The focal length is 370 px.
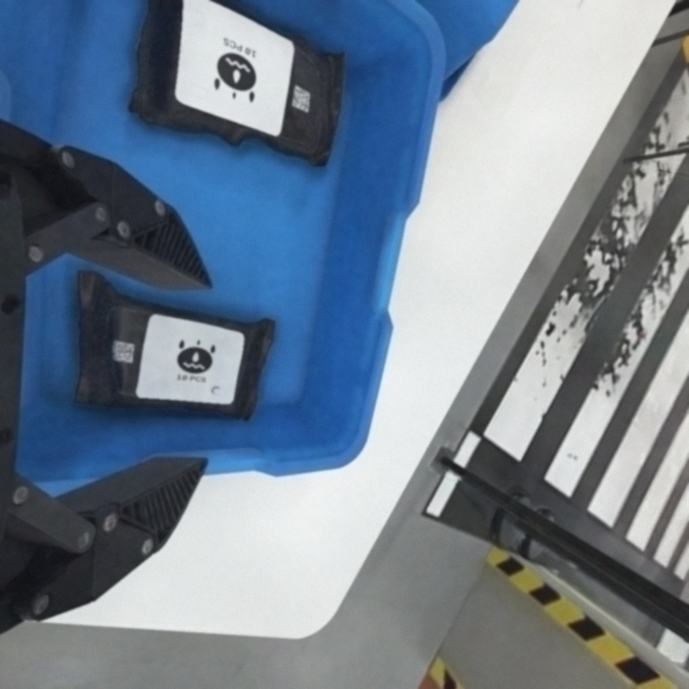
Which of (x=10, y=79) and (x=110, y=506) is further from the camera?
(x=10, y=79)

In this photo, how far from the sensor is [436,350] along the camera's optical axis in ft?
1.385

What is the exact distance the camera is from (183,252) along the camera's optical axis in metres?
0.154

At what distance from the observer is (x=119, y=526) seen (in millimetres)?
115

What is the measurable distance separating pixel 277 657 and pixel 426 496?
0.834 meters

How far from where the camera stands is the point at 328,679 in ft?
5.180

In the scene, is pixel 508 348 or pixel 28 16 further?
pixel 508 348

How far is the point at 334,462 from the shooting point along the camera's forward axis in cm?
28.0

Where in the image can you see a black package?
(133,338)

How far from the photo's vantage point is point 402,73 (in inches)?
10.54

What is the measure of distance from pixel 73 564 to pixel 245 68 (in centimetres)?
26.5

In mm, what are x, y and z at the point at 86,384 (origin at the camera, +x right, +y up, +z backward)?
(-168, -26, -244)

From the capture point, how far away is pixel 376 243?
28.4 cm

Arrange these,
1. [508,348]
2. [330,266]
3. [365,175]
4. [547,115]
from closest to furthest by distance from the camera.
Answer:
[365,175]
[330,266]
[547,115]
[508,348]

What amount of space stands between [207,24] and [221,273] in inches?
5.82

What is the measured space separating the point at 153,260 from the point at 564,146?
1.695ft

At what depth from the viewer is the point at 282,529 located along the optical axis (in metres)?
0.366

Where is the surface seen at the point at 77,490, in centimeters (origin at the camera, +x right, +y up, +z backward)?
(-9.2, -5.0, -12.8)
